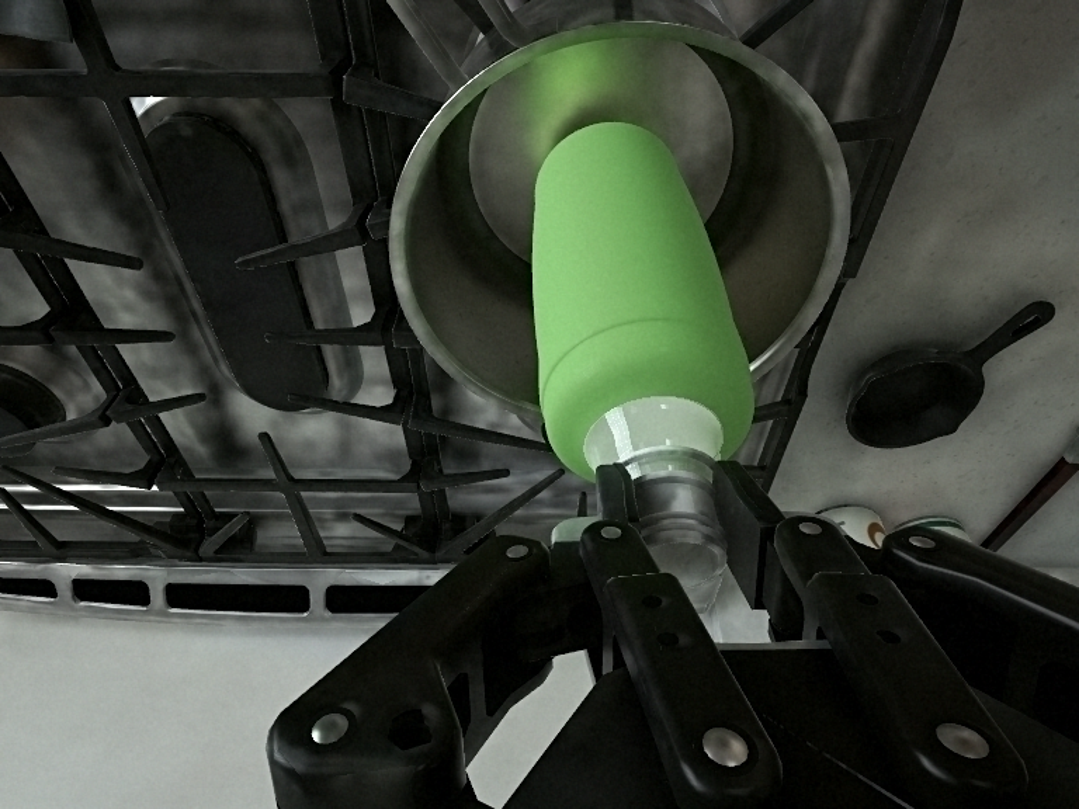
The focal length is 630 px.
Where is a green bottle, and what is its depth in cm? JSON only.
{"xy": [616, 261], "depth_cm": 19.7}
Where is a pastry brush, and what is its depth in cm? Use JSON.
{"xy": [1031, 500], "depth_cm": 56.7}
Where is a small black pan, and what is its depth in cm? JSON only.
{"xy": [920, 396], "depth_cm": 48.7}
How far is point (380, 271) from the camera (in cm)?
39.6
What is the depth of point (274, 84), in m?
0.29
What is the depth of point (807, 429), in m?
0.52
